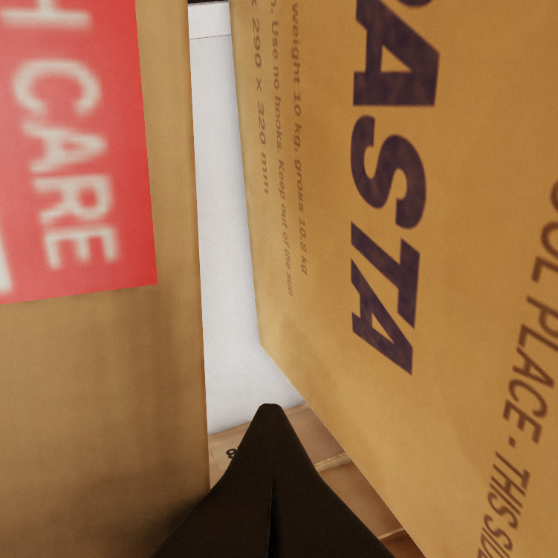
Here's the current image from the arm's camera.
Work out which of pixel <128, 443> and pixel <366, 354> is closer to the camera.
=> pixel <128, 443>
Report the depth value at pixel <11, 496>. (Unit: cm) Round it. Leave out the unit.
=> 6
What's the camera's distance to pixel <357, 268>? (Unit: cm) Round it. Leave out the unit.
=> 23
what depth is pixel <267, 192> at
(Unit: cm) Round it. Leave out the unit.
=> 31
